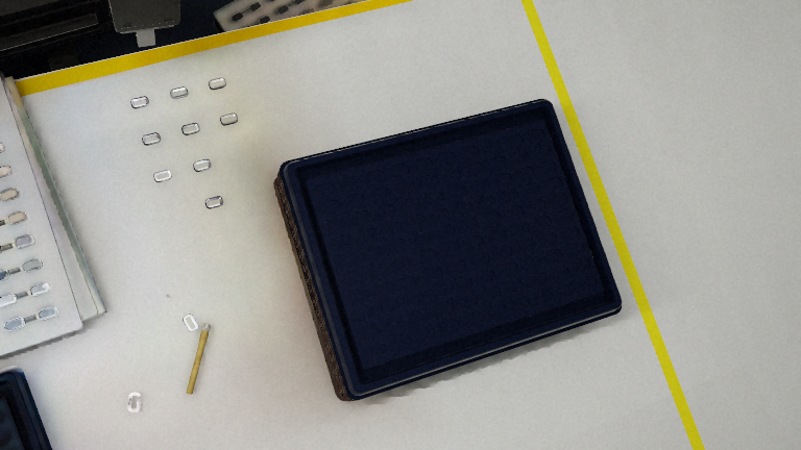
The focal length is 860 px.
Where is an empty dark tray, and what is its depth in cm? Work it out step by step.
Pixel: (430, 273)
Opposite edges: (312, 283), (584, 193)
Size in pixels = sqrt((584 - 312)**2 + (283 - 193)**2) = 287 px
Real size ~ 25.6 cm
Depth = focal length * real size / size in pixels = 860 * 25.6 / 287 = 76.7 cm
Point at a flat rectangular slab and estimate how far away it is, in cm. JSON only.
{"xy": [41, 171], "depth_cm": 71.3}
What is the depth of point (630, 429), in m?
0.799
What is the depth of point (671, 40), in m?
0.900
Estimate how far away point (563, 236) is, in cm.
75.4
